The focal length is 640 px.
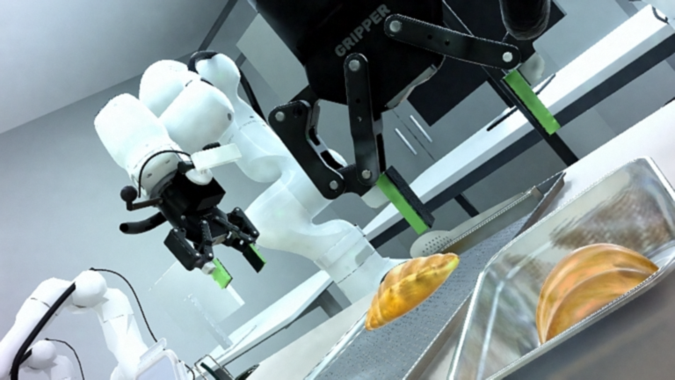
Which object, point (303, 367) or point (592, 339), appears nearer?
point (592, 339)

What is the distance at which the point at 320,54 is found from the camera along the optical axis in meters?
0.338

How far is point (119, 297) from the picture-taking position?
222.9 cm

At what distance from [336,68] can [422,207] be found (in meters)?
0.089

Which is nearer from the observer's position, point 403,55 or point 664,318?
point 664,318

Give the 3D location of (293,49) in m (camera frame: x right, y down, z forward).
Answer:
(-0.023, -0.073, 0.336)

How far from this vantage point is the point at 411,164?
9.288ft

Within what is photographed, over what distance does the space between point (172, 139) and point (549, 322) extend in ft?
2.623

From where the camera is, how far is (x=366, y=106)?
331 mm

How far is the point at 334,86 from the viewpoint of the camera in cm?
34.0

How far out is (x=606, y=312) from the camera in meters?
0.244

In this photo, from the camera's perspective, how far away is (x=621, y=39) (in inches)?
57.89

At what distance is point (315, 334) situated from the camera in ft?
3.743

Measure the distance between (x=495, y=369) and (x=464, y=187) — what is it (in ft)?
4.469

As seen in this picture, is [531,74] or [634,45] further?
[634,45]

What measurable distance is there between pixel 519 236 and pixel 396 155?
7.969ft

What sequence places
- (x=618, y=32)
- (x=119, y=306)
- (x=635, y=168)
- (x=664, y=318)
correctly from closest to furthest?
1. (x=664, y=318)
2. (x=635, y=168)
3. (x=618, y=32)
4. (x=119, y=306)

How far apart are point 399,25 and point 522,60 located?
0.209 feet

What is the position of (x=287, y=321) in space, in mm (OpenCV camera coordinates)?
(-177, 470, 2290)

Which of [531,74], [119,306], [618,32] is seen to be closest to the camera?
[531,74]

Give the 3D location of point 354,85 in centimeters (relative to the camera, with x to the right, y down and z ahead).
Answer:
(0.9, -5.4, 33.0)

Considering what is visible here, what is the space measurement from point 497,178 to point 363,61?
7.837 feet

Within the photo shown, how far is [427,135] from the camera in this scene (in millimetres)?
2712
